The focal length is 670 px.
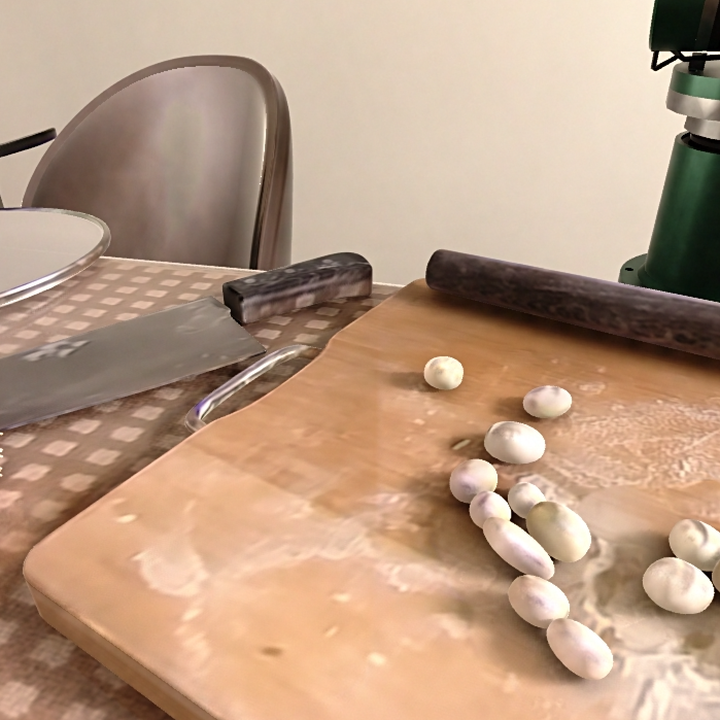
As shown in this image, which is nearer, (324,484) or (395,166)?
(324,484)

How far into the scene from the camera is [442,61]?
1617mm

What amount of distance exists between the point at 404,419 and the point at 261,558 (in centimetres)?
9.8

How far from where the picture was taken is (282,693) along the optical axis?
17.6cm

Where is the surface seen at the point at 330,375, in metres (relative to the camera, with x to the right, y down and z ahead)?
(-0.015, 0.008, 0.325)

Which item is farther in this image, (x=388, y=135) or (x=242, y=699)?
(x=388, y=135)

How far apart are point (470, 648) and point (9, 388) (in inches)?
10.84

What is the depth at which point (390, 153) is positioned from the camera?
68.95 inches

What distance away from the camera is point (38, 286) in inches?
17.93

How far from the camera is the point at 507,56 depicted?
1.572 m

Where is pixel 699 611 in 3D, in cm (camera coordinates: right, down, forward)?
(9.9, 7.4, 20.0)

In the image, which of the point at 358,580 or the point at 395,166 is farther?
the point at 395,166

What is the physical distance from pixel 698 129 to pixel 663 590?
39.8cm

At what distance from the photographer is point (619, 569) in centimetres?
21.7

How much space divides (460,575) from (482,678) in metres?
0.038

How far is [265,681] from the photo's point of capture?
0.179 m

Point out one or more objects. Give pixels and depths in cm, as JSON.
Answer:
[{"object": "cleaver", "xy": [152, 345], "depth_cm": 37.8}, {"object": "dark rolling pin", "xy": [632, 307], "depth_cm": 33.6}]

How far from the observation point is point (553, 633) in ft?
0.604
